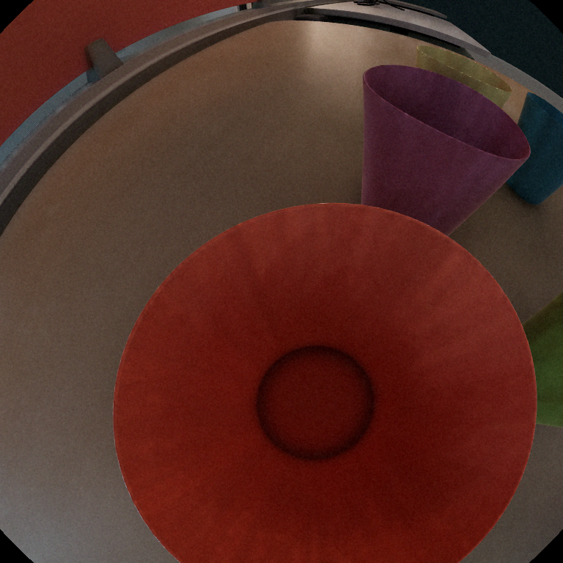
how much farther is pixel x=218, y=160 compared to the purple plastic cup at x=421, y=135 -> Something like 4 inches.
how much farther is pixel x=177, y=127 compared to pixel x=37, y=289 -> Something like 3 inches.
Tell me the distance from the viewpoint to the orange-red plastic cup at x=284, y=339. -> Its depth is about 4 inches.
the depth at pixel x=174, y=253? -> It's roughly 6 inches from the lens.
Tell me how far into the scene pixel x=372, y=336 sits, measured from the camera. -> Pixel x=372, y=336 sits about 3 inches away.
